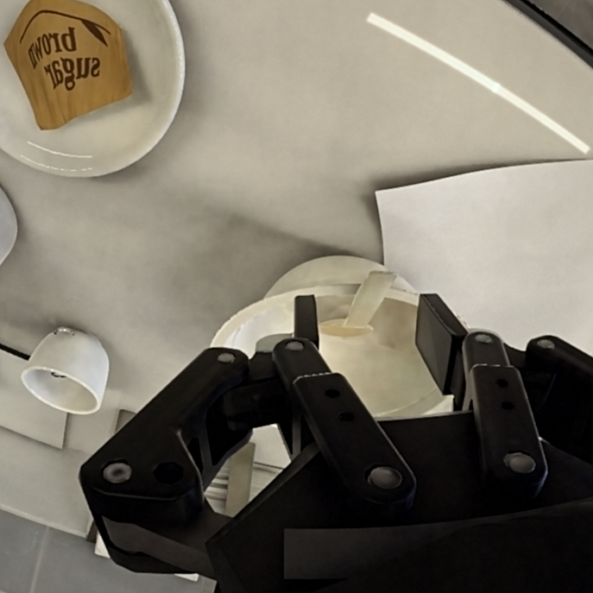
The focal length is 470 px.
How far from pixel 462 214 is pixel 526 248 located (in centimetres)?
5.5

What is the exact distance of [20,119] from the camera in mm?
194

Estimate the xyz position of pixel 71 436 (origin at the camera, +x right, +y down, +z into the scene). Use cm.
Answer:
(-26.0, 16.9, 49.2)

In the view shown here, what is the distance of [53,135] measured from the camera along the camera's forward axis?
0.662 ft

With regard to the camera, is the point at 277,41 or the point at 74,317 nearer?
the point at 277,41

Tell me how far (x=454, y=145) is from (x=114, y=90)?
0.163 meters

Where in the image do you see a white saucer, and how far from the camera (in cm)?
[97, 141], 20.4 cm

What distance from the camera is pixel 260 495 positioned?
3.40 inches

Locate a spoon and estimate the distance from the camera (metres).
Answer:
(381, 280), 0.184 metres

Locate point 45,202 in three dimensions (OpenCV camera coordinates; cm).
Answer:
(-14.9, -5.3, 24.7)

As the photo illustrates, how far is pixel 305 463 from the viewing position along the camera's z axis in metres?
0.090

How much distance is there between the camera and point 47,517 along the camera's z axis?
452 mm

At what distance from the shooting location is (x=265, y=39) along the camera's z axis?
0.589 feet

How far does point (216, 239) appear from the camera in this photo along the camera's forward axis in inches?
10.42

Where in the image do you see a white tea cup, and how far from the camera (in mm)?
(64, 352), 302 mm

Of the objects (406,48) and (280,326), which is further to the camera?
(280,326)

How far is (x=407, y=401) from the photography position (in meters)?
0.303

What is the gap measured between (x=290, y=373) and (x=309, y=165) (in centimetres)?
14.2

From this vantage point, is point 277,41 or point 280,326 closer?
point 277,41

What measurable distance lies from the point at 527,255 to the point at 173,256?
0.713ft
